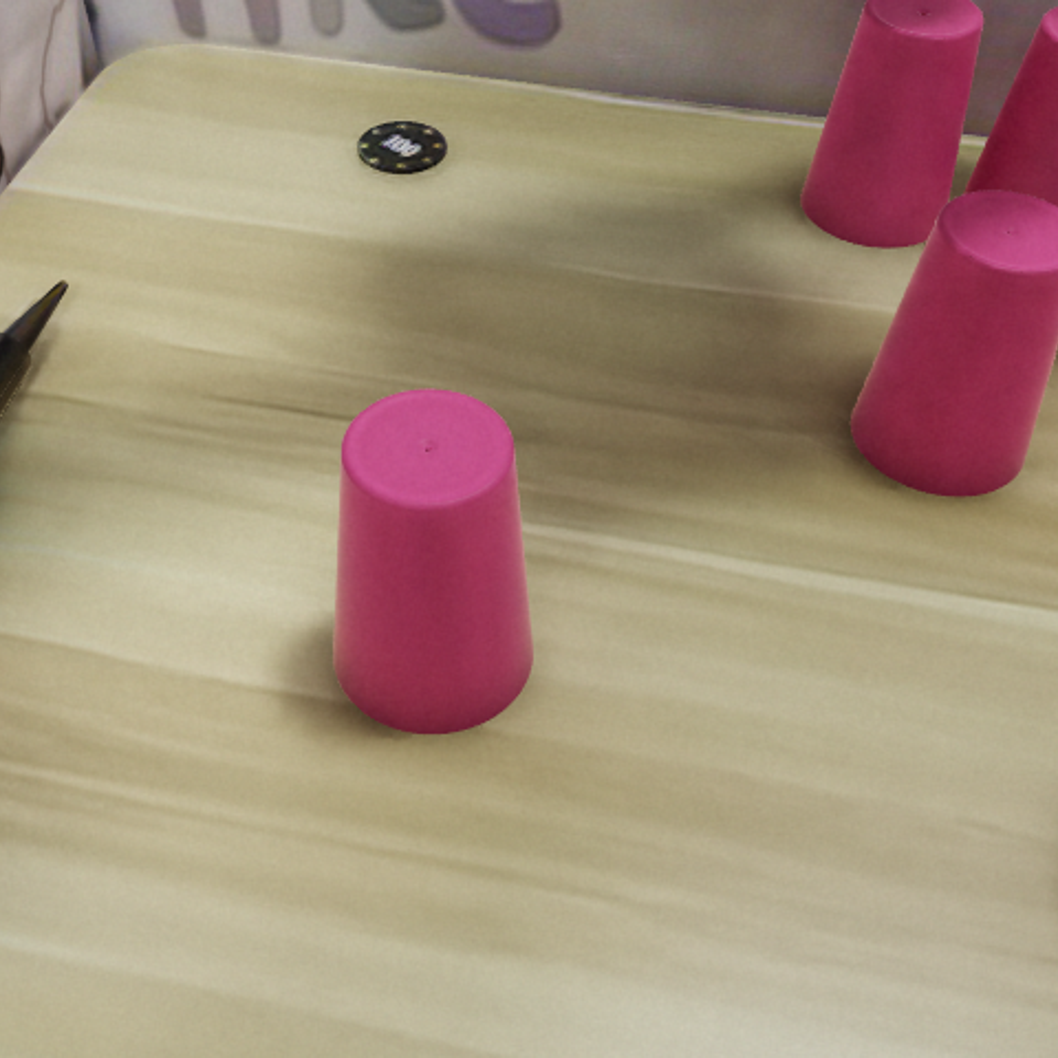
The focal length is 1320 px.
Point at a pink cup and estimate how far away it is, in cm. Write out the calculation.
Position in the image: (468, 633)
Endpoints: (433, 387), (433, 733)
Size in pixels = 733 − 387 = 346 px
Physical size ≈ 9.7 cm
Depth = focal length × physical size ÷ size in pixels = 1320 × 9.7 ÷ 346 = 37.0 cm
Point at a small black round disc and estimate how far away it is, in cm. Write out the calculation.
Position in the image: (408, 157)
Endpoints: (357, 147), (447, 147)
Size in pixels = 447 − 357 = 90 px
Physical size ≈ 3.9 cm
Depth = focal length × physical size ÷ size in pixels = 1320 × 3.9 ÷ 90 = 57.2 cm
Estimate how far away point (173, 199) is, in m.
0.55
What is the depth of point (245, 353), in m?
0.48
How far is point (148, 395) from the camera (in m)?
0.47
